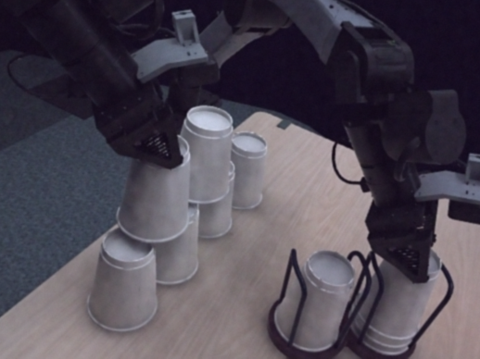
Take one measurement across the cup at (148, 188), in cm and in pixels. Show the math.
Actual span ≈ 7.3 cm
Edge pixels: (124, 188), (188, 189)
Apparent span = √((188 − 124)² + (189 − 188)²) = 64 px
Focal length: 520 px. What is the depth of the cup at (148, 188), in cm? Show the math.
Depth = focal length × actual span / apparent span = 520 × 7.3 / 64 = 59.3 cm
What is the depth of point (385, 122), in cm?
52.9
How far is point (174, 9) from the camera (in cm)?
230.2
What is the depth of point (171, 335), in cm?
64.8
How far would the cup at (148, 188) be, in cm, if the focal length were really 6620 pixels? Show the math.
Depth = focal length × actual span / apparent span = 6620 × 7.3 / 64 = 755.1 cm
